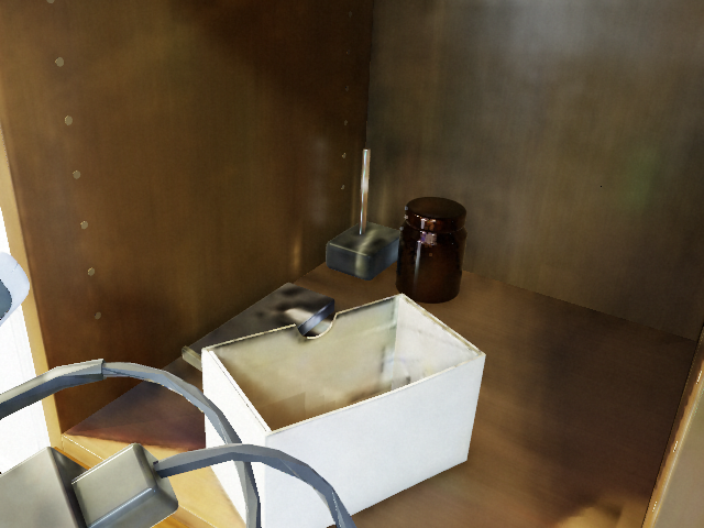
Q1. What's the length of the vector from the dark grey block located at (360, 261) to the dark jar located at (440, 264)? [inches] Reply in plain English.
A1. About 3.2 inches apart.

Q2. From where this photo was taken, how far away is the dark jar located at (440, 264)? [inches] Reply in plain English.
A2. Around 23.1 inches.

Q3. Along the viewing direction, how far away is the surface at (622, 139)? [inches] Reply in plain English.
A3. I'd say 21.4 inches.

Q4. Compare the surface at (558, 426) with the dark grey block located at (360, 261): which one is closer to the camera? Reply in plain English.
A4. The surface at (558, 426) is in front.

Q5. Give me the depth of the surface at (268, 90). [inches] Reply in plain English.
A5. It's about 20.6 inches away.

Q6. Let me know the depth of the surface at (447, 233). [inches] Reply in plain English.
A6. 22.8 inches or so.

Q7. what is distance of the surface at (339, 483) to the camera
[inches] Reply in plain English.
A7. I'd estimate 14.5 inches.

